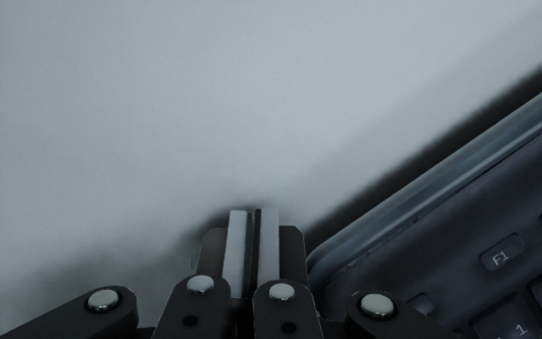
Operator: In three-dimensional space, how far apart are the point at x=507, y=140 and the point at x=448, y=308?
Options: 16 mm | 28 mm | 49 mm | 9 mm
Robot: 49 mm
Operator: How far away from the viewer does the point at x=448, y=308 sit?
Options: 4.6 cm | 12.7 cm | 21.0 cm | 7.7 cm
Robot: 12.7 cm
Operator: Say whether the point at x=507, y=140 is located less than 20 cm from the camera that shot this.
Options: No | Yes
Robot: Yes
